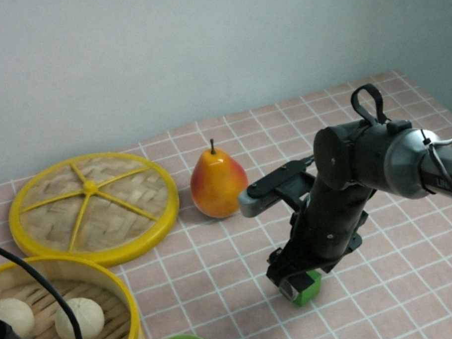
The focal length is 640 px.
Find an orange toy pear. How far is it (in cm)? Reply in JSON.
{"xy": [218, 172], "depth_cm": 83.1}
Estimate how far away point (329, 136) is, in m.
0.57
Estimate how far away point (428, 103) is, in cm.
108.7
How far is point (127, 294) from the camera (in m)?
0.69
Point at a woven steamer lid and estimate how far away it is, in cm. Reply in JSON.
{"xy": [129, 190], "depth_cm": 87.1}
